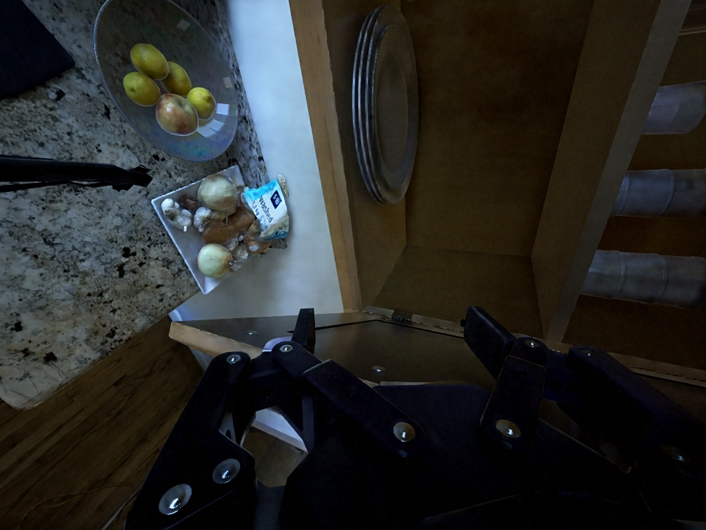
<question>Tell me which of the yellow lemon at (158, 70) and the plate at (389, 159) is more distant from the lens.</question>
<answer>the yellow lemon</answer>
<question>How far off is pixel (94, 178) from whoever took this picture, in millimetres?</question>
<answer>83 millimetres</answer>
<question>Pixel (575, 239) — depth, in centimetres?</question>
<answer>35 centimetres</answer>
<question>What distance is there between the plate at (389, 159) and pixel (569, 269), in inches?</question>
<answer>12 inches</answer>
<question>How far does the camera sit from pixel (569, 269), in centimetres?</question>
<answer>36 centimetres</answer>
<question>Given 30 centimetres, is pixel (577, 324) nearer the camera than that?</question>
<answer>nope</answer>
